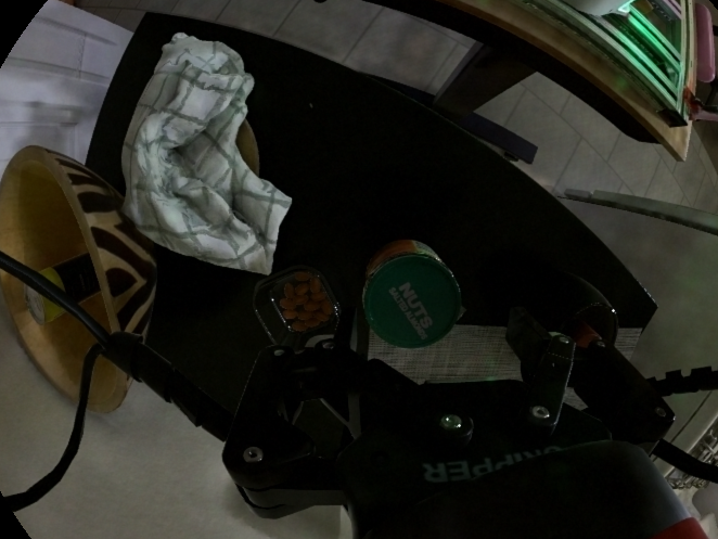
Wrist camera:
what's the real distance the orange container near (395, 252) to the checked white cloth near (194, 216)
Roughly 19.1 centimeters

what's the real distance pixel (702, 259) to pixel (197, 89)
Roughly 83.5 centimeters

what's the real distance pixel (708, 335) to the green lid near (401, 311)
Roughly 57.5 centimeters

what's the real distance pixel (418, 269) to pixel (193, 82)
Roughly 25.3 centimeters

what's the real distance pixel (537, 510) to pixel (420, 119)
Roughly 31.0 centimeters

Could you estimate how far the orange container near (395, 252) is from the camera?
Roughly 26.3 centimeters

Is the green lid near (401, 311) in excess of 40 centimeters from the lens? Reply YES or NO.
NO

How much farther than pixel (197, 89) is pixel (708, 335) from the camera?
Roughly 4.6 centimeters

